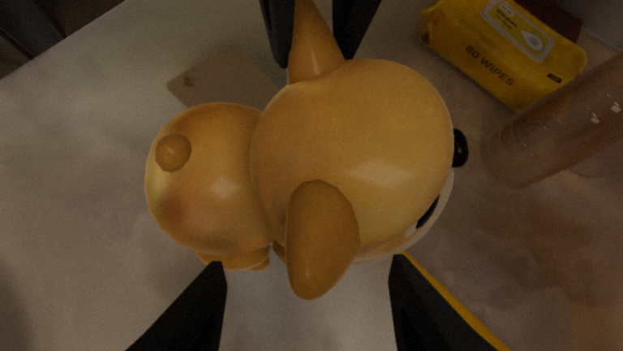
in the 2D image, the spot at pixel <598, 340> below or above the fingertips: below
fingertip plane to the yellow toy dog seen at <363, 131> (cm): 3.7
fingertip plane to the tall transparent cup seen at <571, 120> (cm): 19.3
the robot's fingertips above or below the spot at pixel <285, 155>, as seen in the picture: below
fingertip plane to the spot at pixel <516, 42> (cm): 33.8
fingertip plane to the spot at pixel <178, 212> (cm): 3.5
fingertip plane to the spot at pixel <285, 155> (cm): 3.5
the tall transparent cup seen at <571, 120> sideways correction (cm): right 23.6
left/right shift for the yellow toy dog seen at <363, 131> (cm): right 2.0
